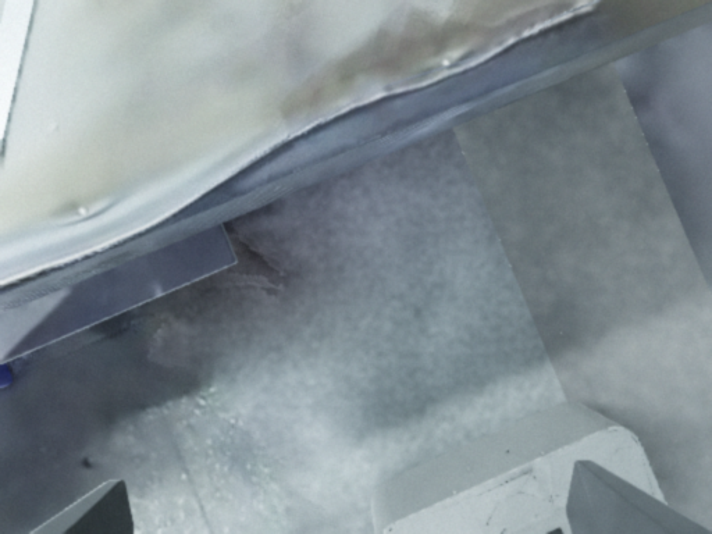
Could you check which is nearer to the camera, the surface at [625, 75] or the surface at [130, 121]?
surface at [130, 121]

Which lies at the greater depth: the surface at [280, 519] or the surface at [35, 59]?
surface at [280, 519]

Compute the depth of the surface at [102, 60] in camera coordinates. (Unit: cm) Roughly is fine. Just the number.
34

how far away is the surface at [145, 494] from the camera in this shot
(Unit: cm) Roughly is fine. Just the number.
113

Tell me if the surface at [349, 245] is beyond 170 centimeters from the camera. (Y/N)
N.

